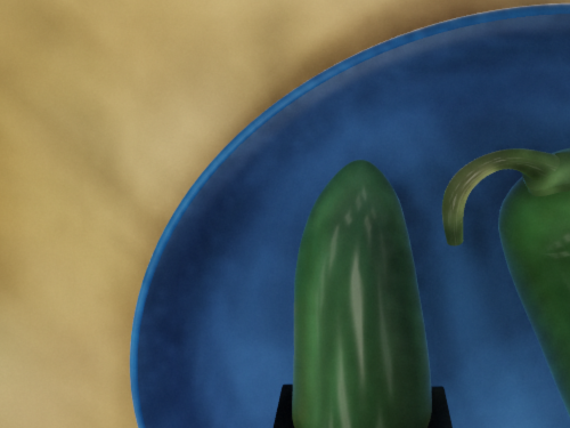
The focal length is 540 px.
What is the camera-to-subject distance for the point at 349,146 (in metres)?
0.123

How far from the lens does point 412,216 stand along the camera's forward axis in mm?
128

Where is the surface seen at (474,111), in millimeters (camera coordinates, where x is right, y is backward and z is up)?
(42, -115, 23)

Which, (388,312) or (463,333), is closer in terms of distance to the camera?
(388,312)

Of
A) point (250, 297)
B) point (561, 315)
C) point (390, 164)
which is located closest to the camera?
point (561, 315)

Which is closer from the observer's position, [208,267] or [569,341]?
[569,341]

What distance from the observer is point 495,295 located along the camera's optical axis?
133 mm

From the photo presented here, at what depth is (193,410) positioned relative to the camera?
155mm

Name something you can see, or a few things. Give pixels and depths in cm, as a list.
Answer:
- green vegetable [358,275]: 10.1 cm

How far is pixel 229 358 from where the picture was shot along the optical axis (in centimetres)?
15.2

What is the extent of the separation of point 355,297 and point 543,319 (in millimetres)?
39

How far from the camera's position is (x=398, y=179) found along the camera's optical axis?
0.124 metres

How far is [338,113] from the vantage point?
119 millimetres

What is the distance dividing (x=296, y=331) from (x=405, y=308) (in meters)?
0.022

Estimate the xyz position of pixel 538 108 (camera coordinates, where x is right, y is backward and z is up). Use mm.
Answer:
(56, -113, 23)

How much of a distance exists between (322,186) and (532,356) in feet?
0.242

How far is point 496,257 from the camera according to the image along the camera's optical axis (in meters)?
0.129

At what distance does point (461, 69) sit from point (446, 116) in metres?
0.011
